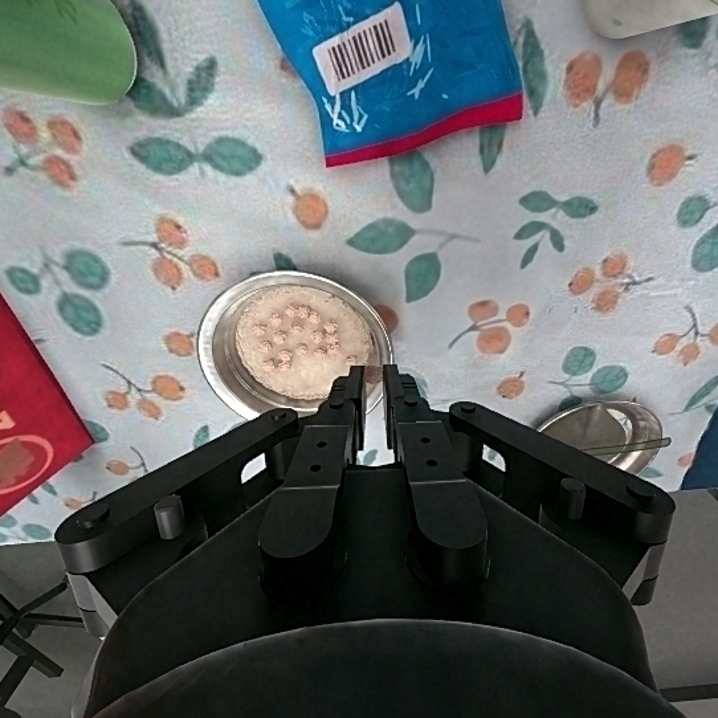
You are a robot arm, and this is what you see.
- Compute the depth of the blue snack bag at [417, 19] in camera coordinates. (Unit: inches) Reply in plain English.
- Looks like 6in.
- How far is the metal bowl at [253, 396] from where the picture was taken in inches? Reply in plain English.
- Close to 11in.
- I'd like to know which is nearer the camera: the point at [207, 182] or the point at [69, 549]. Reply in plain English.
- The point at [69, 549], by the look of it.
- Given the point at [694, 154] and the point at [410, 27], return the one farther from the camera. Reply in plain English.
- The point at [694, 154] is deeper.
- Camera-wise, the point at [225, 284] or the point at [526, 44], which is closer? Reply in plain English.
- That's the point at [526, 44].
